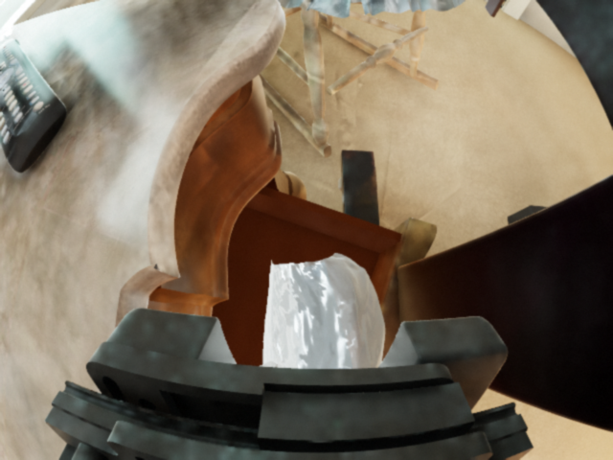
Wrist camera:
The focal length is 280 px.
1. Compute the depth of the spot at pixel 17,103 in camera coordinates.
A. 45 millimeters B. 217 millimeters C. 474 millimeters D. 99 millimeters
D. 99 millimeters
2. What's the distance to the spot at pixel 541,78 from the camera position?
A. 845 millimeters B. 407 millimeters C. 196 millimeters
A. 845 millimeters
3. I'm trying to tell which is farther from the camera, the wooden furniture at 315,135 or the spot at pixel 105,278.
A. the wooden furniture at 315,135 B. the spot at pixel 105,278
A. the wooden furniture at 315,135
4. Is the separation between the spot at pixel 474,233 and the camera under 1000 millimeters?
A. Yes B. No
A. Yes
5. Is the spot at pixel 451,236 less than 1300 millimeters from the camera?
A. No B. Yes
B. Yes
